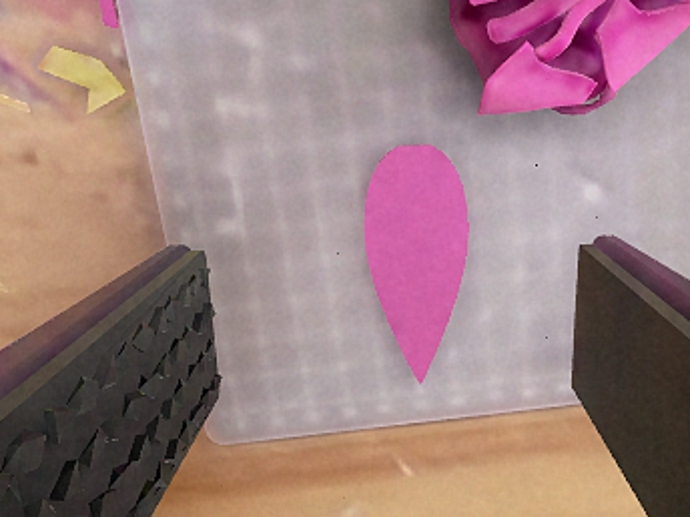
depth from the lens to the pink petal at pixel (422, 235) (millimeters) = 137
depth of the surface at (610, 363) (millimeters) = 69
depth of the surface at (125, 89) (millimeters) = 138
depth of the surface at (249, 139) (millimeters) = 137
